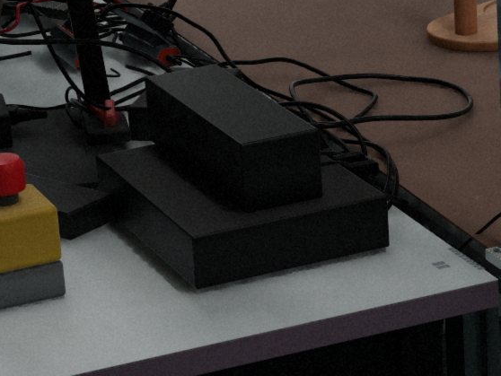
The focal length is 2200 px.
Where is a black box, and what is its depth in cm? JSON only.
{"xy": [249, 173], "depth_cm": 189.4}
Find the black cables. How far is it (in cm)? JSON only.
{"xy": [118, 20], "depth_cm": 268.0}
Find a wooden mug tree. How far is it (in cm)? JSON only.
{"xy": [479, 19], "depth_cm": 252.3}
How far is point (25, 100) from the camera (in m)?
2.44
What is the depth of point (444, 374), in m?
3.39
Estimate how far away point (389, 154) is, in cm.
211.1
